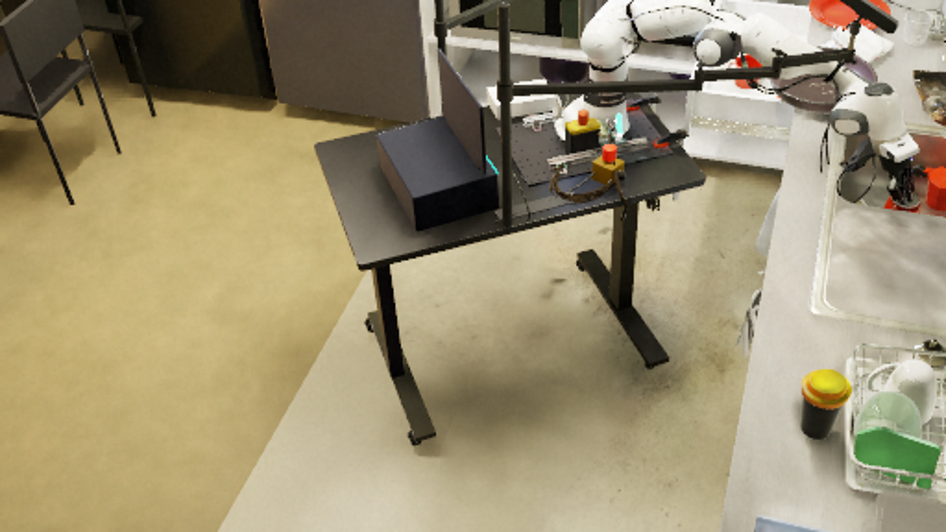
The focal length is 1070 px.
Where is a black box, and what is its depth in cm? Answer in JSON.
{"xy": [416, 163], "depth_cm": 302.2}
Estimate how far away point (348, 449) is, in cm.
346.5
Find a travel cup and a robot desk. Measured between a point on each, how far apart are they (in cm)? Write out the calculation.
Travel cup: at (824, 383), depth: about 216.6 cm
Robot desk: at (361, 187), depth: about 314.6 cm
Offset across the image: about 113.8 cm
Depth offset = 314.6 - 216.6 = 98.0 cm
Total distance = sqrt(offset across the image^2 + depth offset^2) = sqrt(113.8^2 + 98.0^2) = 150.2 cm
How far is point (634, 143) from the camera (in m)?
3.197
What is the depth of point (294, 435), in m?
3.519
